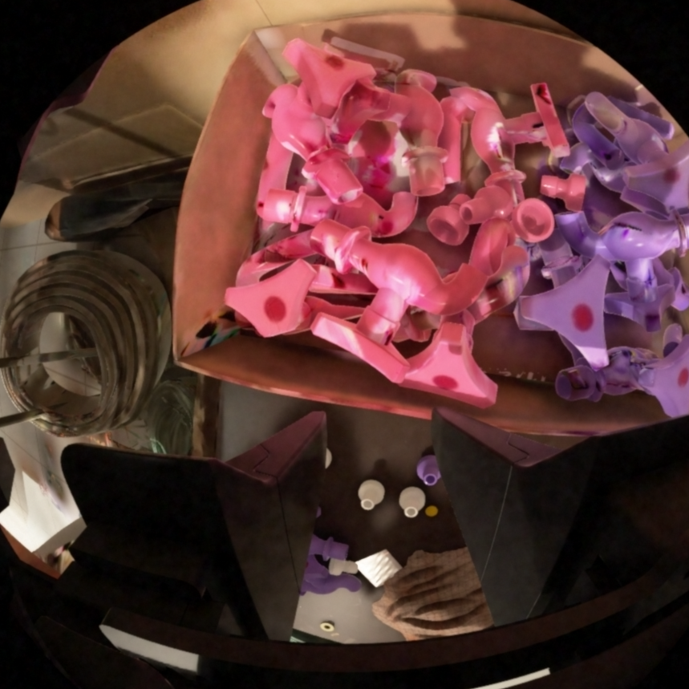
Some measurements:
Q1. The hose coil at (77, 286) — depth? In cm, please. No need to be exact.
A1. 39 cm

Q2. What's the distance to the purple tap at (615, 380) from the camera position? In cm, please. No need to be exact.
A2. 14 cm

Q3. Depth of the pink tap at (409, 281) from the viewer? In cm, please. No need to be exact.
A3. 15 cm

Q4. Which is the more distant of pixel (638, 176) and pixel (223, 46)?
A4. pixel (223, 46)

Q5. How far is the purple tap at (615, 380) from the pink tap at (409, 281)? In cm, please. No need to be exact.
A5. 13 cm

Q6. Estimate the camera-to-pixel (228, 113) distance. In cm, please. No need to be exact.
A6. 17 cm

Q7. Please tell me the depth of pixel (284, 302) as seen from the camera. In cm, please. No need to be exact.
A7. 16 cm

